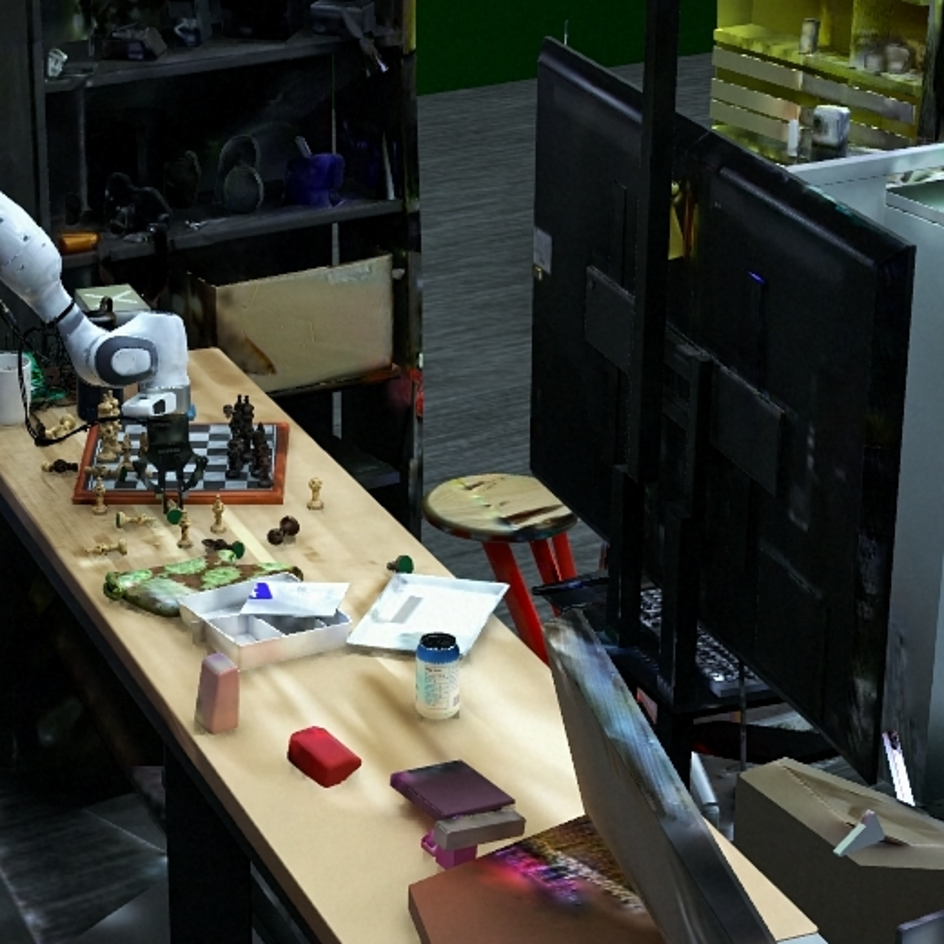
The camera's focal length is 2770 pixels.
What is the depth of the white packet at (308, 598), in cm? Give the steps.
Real size: about 14.8 cm
Opposite edges: (249, 597), (341, 600)
Size in the image = sqrt((341 - 249)^2 + (600 - 597)^2) = 92 px
Distance = focal length * real size / size in the image = 2770 * 14.8 / 92 = 445.6 cm
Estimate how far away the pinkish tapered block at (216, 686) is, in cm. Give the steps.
Real size: about 11.8 cm
Opposite edges: (216, 653), (216, 732)
Size in the image = 732 - 653 = 79 px
Distance = focal length * real size / size in the image = 2770 * 11.8 / 79 = 413.7 cm
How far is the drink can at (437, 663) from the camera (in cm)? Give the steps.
Real size: about 13.0 cm
Opposite edges: (437, 631), (437, 718)
Size in the image = 718 - 631 = 87 px
Distance = focal length * real size / size in the image = 2770 * 13.0 / 87 = 413.9 cm
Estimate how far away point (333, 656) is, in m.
4.367
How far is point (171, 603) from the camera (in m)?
4.483
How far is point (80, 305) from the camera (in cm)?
552.5
